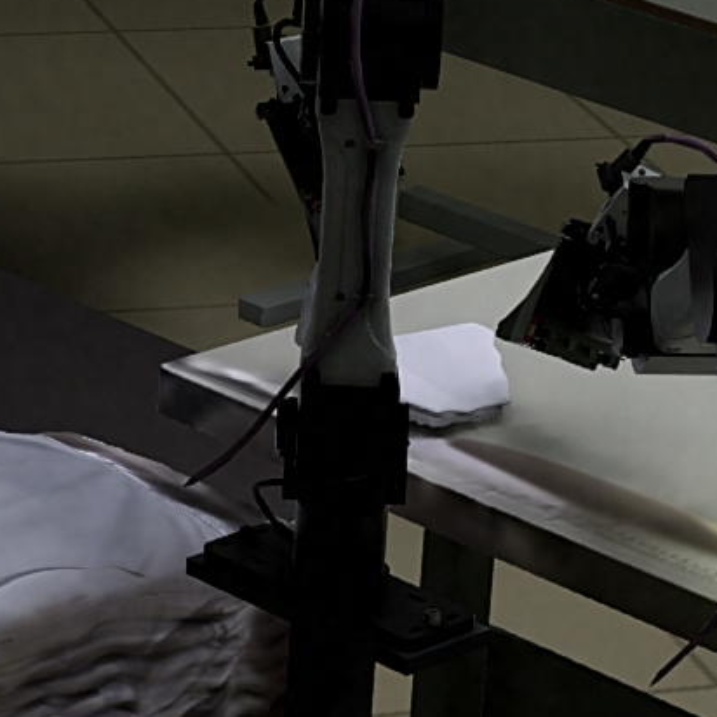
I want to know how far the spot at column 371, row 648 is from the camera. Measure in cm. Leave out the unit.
288
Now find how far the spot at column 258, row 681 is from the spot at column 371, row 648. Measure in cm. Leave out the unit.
37
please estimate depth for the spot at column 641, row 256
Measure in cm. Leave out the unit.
312
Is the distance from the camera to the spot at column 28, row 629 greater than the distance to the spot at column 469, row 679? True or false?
False
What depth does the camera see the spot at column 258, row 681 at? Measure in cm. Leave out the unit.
324
